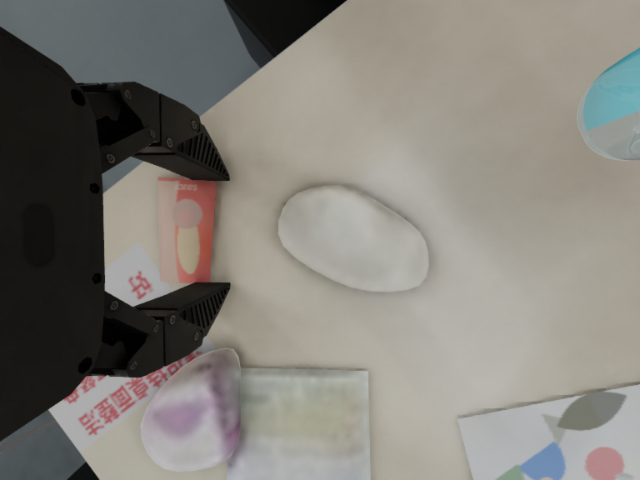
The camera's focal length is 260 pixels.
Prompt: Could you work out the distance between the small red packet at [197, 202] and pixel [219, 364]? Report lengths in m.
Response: Approximately 0.116 metres.

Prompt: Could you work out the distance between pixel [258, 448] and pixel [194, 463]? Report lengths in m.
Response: Approximately 0.044 metres.

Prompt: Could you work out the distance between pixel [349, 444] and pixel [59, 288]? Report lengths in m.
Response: Approximately 0.205 metres.

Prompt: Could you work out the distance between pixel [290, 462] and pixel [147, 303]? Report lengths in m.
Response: Approximately 0.156 metres.

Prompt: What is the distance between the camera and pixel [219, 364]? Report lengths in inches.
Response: I'd say 7.0 inches.

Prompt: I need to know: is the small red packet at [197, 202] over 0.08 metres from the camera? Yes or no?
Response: Yes.

